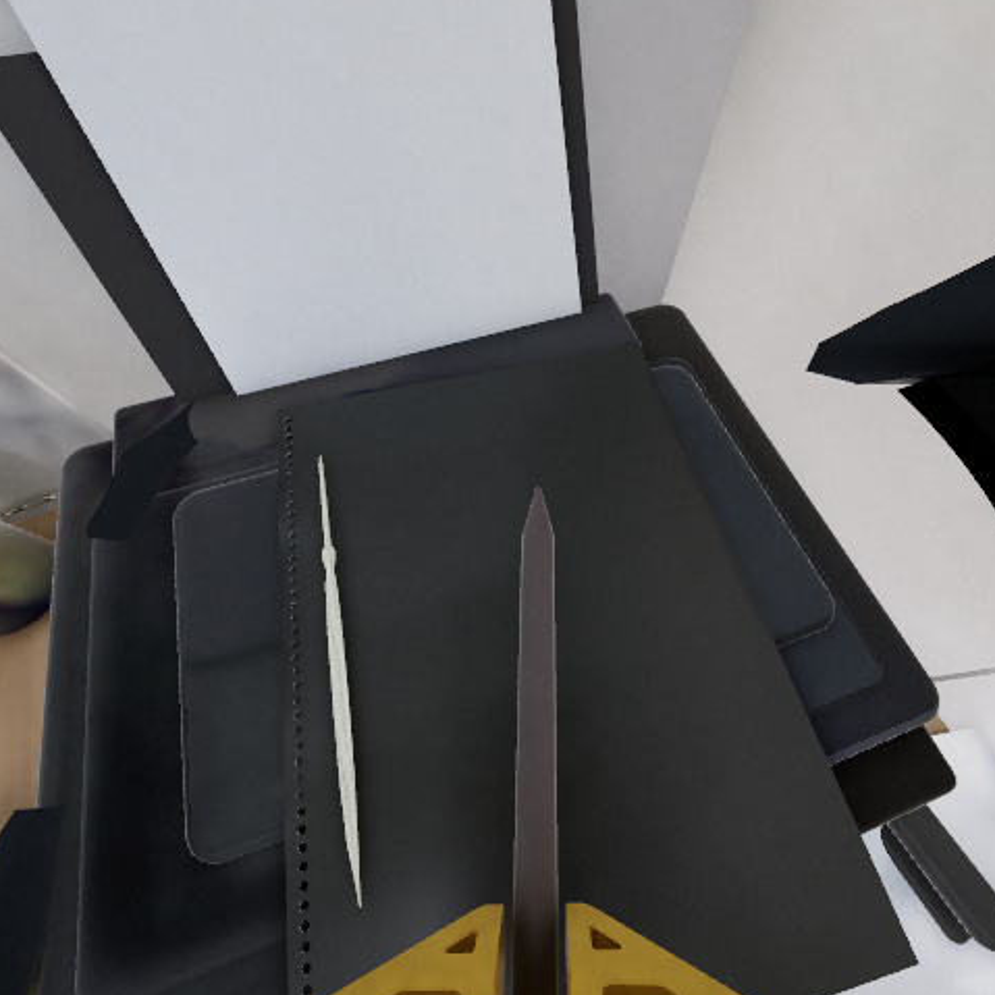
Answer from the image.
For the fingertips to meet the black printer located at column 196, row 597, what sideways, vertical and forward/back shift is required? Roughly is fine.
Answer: 16 centimetres left, 3 centimetres up, 12 centimetres forward.
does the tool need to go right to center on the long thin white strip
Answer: No.
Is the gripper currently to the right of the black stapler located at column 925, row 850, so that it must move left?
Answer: No.
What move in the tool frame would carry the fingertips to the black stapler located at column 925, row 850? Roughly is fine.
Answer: 23 centimetres right, 14 centimetres down, 15 centimetres forward.
